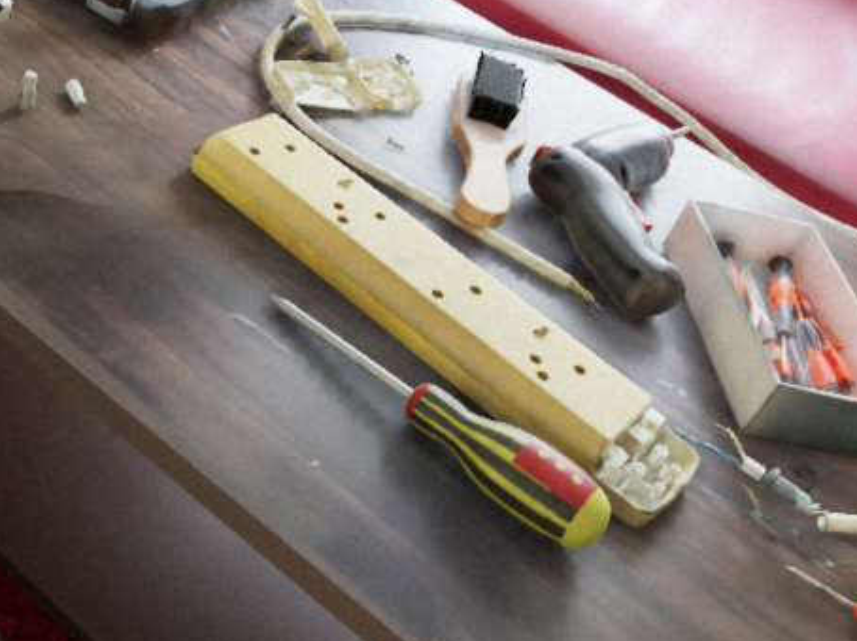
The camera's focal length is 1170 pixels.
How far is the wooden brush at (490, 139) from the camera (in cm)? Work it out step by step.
Physical size ~ 4.9 cm
Opposite edges: (453, 138), (526, 140)
Apparent size = sqrt((526 - 453)**2 + (140 - 138)**2) = 73 px
Distance from the camera = focal length * physical size / apparent size = 1170 * 4.9 / 73 = 78.5 cm
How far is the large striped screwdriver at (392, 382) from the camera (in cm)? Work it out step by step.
Physical size ~ 19.4 cm
Opposite edges: (268, 294), (602, 532)
Apparent size = sqrt((602 - 268)**2 + (532 - 294)**2) = 410 px
Distance from the camera = focal length * physical size / apparent size = 1170 * 19.4 / 410 = 55.4 cm
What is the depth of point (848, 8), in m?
1.274
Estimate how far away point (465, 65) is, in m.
0.848
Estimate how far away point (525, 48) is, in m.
0.886
